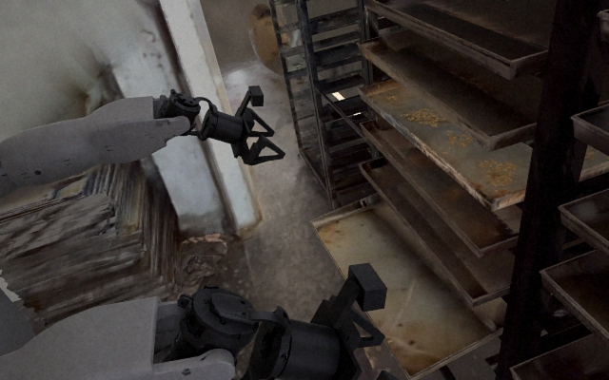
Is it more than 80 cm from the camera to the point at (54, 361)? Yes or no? no
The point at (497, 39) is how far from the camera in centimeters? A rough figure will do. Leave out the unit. 56
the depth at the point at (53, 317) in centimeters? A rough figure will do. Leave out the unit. 146
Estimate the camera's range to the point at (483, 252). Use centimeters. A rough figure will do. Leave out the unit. 60
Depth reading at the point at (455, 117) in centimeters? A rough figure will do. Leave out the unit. 55
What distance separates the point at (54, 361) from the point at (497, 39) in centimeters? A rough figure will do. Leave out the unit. 61
